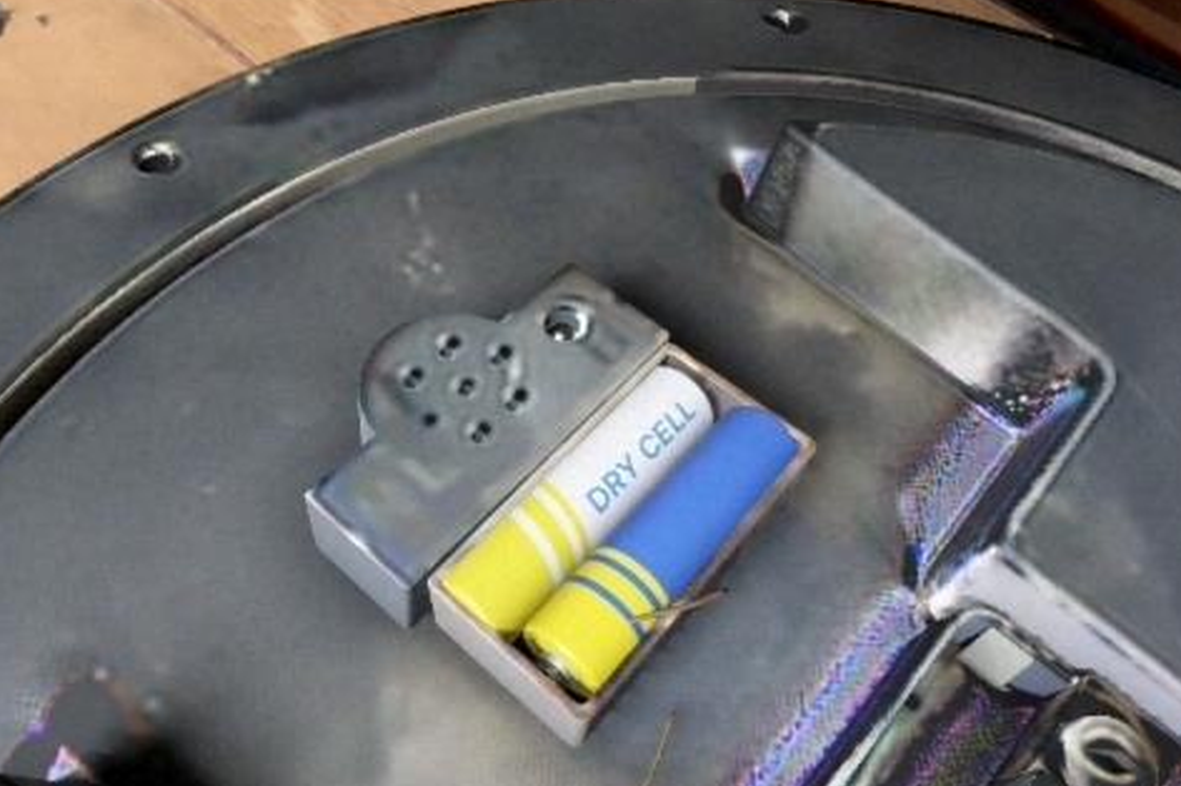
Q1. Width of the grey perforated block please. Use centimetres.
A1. 6.0 centimeters

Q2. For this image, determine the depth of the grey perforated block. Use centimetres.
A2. 12.1 centimeters

